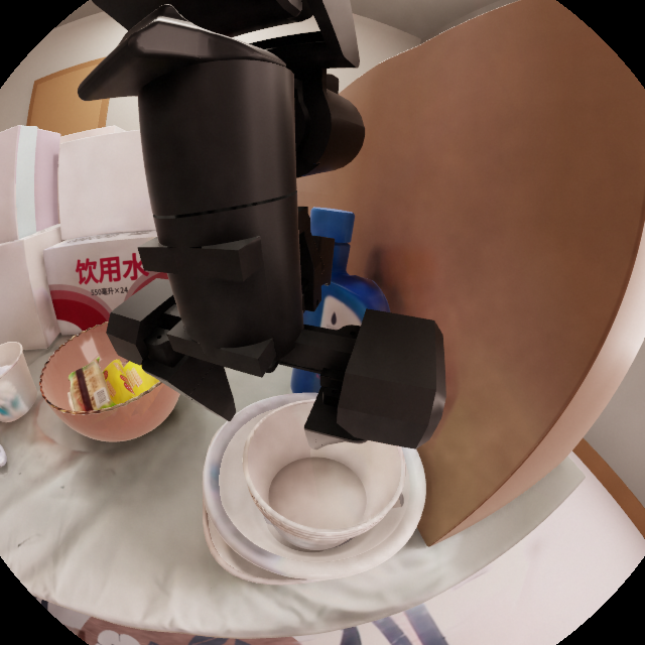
Ranking the surface at 283,82 and the surface at 41,225 by distance from the camera, which comes out farther?
Answer: surface at 41,225
How far is the surface at 389,372 from where the picture was taken? Measure in mm.
Answer: 96
quick q: the surface at 514,271 under 100 mm from the cam? Write 1 for yes and 0 for no.
Answer: 0
